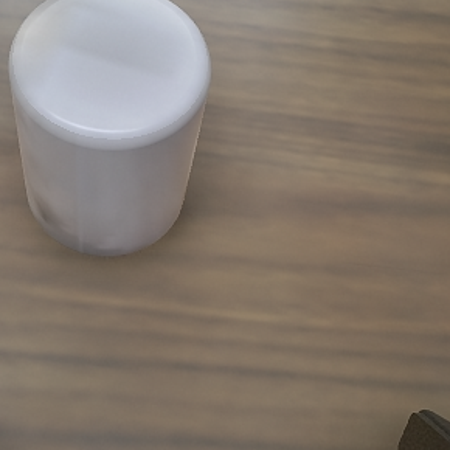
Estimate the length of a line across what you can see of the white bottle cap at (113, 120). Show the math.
True span ≈ 3.0 cm
Endpoints: (15, 120), (201, 120)
Apparent span = 201 - 15 = 186 px
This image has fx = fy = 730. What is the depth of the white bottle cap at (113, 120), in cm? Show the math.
Distance from the camera = focal length · true span / apparent span = 730 · 3.0 / 186 = 11.8 cm
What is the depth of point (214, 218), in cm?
15.6
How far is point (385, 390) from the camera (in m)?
0.141
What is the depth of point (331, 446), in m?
0.136
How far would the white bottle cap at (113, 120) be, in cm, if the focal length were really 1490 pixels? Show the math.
Distance from the camera = focal length · true span / apparent span = 1490 · 3.0 / 186 = 24.0 cm
